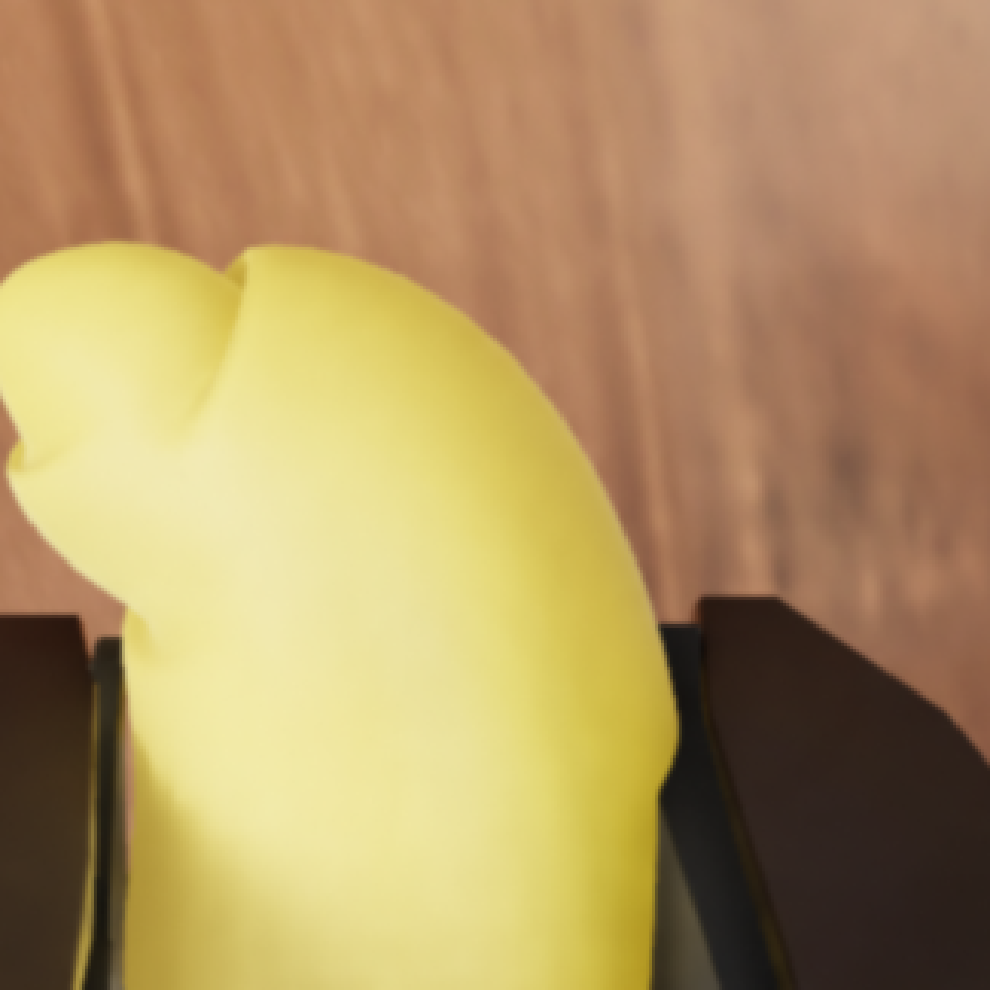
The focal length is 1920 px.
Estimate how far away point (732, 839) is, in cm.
7.2
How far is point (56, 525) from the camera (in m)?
0.071
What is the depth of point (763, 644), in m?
0.081
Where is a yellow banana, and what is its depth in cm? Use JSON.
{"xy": [357, 607], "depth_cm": 6.7}
